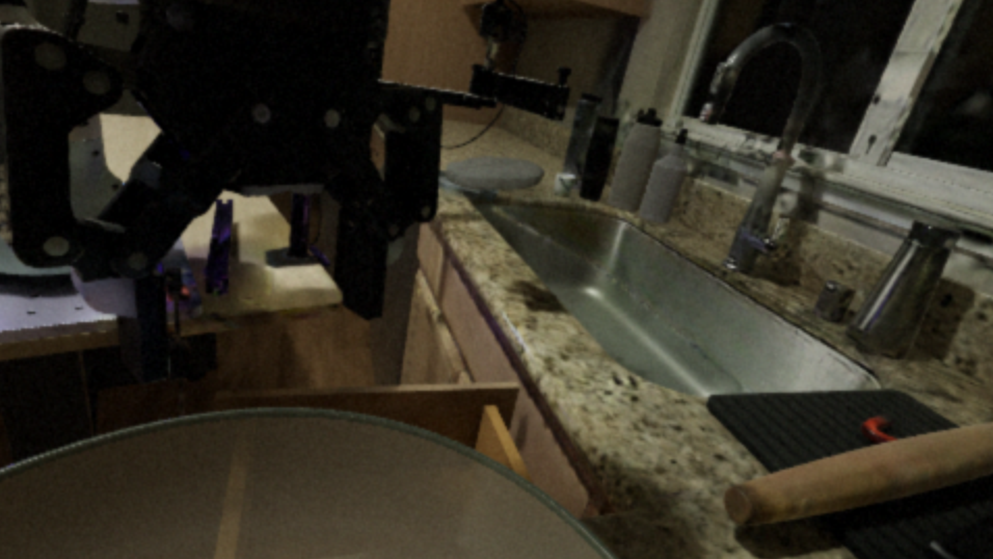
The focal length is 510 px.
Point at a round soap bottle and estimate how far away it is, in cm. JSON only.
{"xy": [651, 206], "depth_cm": 118.6}
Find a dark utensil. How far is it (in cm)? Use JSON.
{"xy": [956, 557], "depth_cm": 34.0}
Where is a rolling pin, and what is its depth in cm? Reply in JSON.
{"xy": [952, 466], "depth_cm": 40.2}
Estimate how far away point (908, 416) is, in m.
0.535
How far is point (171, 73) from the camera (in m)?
0.142
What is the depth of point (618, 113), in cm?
153.4
